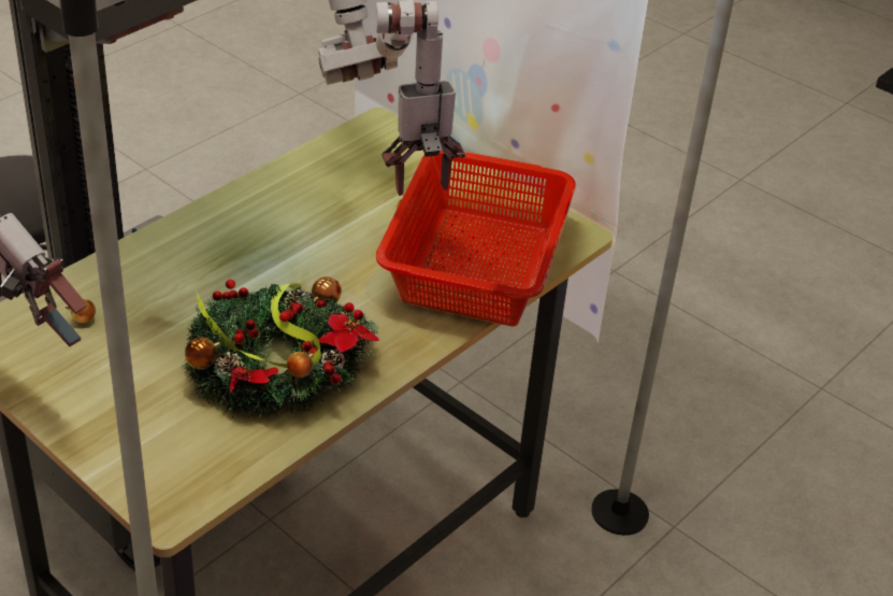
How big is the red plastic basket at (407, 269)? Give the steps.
Actual size ≈ 27.8 cm
Edge pixels: (396, 209), (553, 259)
Size in the image = sqrt((553 - 396)^2 + (259 - 209)^2) = 165 px
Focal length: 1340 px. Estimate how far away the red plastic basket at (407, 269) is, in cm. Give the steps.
Distance = focal length * actual size / size in the image = 1340 * 27.8 / 165 = 225.8 cm
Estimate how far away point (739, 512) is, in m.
2.849
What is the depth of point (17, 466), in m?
2.307
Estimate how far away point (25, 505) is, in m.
2.367
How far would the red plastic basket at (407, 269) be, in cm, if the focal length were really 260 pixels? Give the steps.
Distance = focal length * actual size / size in the image = 260 * 27.8 / 165 = 43.8 cm
